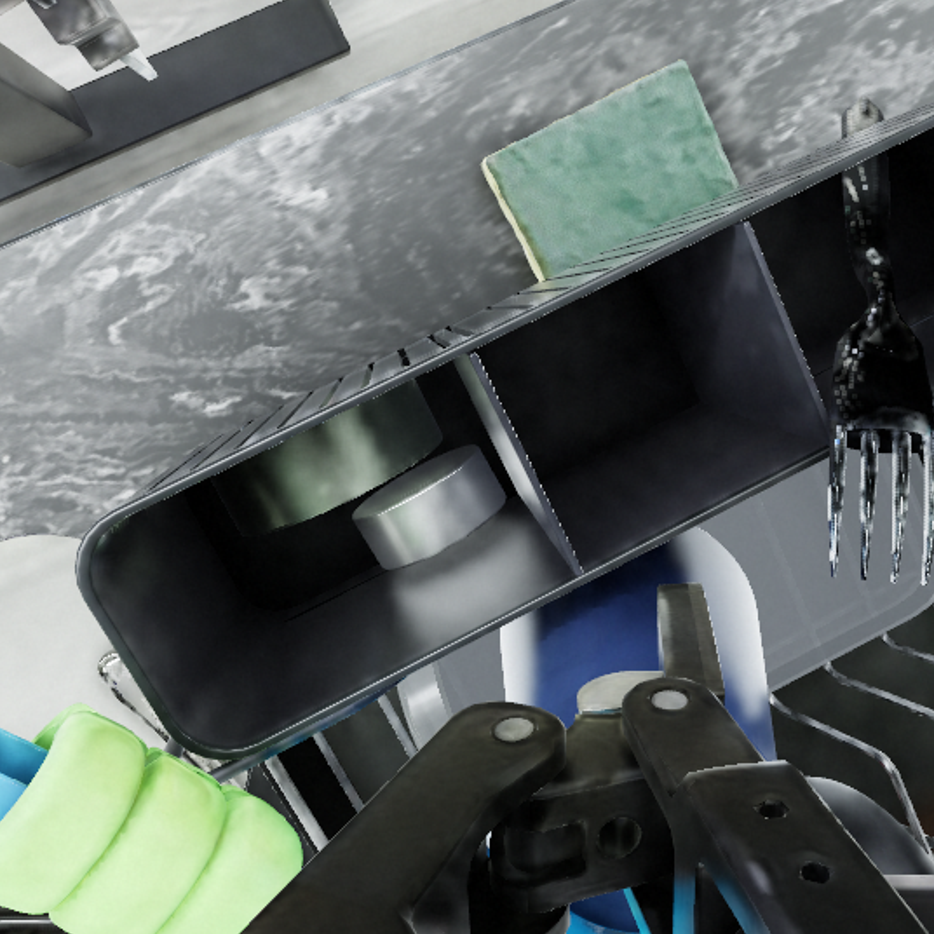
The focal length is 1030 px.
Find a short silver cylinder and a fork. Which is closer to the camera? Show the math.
Short silver cylinder: pixel (417, 521), depth ≈ 28.3 cm
Fork: pixel (872, 415), depth ≈ 23.0 cm
Depths: 23.0 < 28.3
Answer: fork
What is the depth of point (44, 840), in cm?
17.5
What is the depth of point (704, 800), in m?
0.10
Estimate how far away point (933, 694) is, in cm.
43.2
